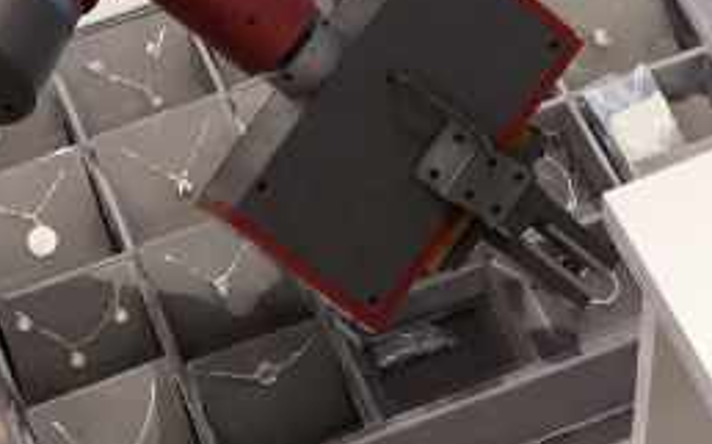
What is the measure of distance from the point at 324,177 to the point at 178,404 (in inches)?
5.56

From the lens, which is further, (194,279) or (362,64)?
(194,279)

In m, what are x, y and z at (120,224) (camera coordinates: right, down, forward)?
(-0.106, 0.001, 1.238)

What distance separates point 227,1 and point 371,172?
0.305 feet

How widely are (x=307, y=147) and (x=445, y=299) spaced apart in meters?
0.157

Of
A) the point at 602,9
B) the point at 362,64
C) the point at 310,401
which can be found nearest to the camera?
the point at 362,64

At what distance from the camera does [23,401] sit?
1.216 m

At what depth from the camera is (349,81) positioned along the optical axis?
3.611 ft

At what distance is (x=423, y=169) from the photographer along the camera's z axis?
111.7 cm

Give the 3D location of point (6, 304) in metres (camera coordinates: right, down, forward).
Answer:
(-0.153, 0.036, 1.212)

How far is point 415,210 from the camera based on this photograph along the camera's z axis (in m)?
1.121

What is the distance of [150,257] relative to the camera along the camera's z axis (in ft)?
4.011

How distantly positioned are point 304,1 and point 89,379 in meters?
0.219

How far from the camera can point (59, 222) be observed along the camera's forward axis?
49.17 inches

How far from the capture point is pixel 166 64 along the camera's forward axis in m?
1.294

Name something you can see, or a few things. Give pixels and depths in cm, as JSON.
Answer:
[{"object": "small clear bag", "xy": [440, 335], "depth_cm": 122.1}]

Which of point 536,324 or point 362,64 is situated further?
point 536,324

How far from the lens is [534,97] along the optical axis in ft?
3.714
